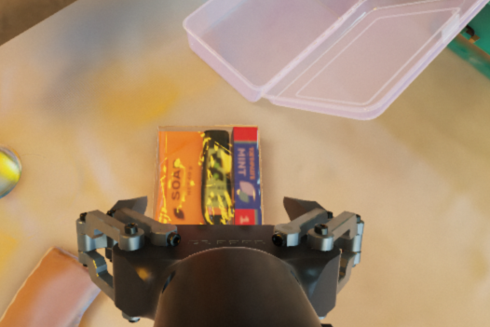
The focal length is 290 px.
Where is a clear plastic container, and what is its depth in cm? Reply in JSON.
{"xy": [289, 40], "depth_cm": 32.4}
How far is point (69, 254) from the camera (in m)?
0.25
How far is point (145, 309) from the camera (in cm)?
10.6
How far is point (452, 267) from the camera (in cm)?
26.1
